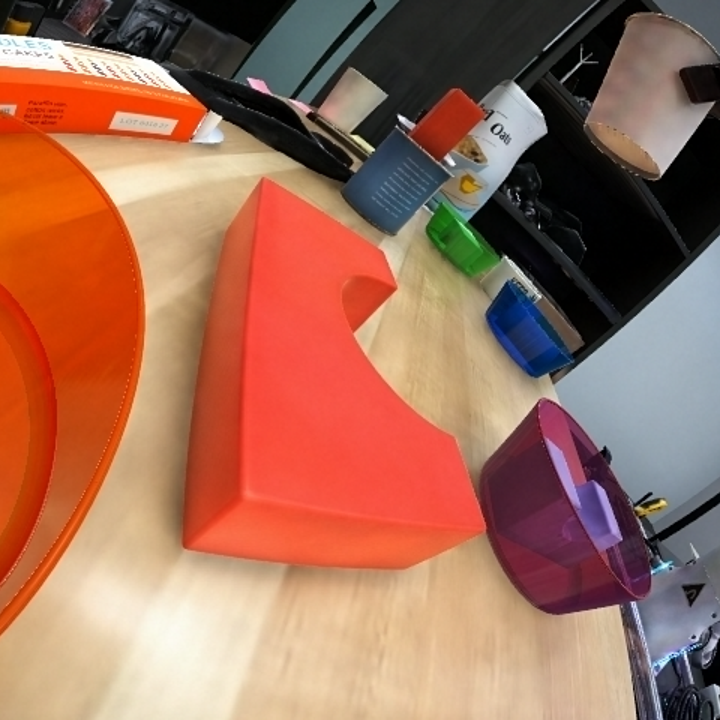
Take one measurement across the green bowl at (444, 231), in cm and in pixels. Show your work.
Actual size ≈ 10.2 cm
Opposite edges: (432, 216), (486, 269)
Size in pixels = sqrt((486 - 432)^2 + (269 - 216)^2) = 76 px
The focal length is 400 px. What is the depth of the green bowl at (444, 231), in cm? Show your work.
Distance from the camera = focal length * actual size / size in pixels = 400 * 10.2 / 76 = 53.7 cm
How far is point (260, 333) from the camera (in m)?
0.094
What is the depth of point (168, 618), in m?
0.066
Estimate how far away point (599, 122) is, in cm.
17.2
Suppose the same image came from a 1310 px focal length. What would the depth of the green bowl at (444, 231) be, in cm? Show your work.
Distance from the camera = focal length * actual size / size in pixels = 1310 * 10.2 / 76 = 175.8 cm
